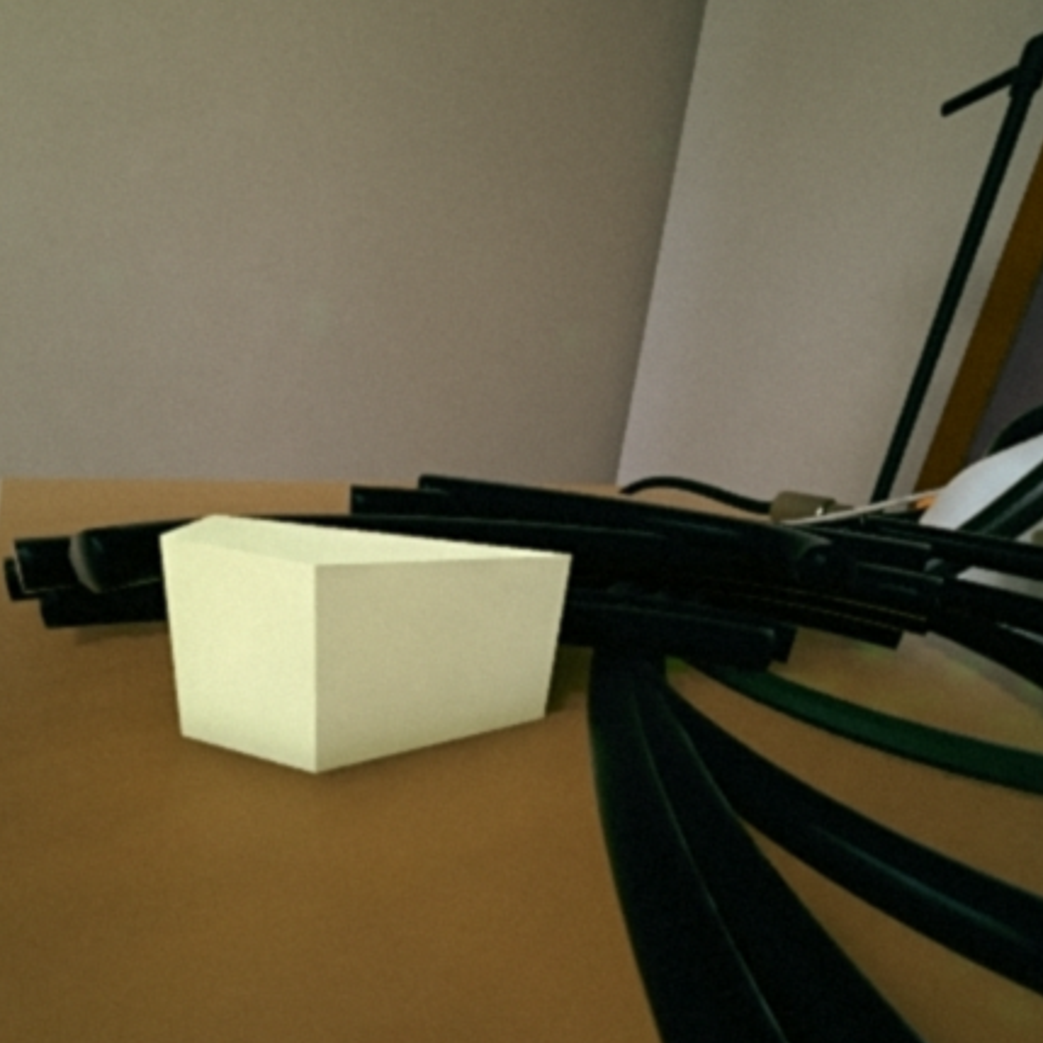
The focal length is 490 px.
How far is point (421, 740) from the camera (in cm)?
8.8
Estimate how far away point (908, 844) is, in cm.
6.2
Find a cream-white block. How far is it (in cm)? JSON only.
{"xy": [339, 643], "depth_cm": 7.3}
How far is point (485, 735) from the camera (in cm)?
9.5
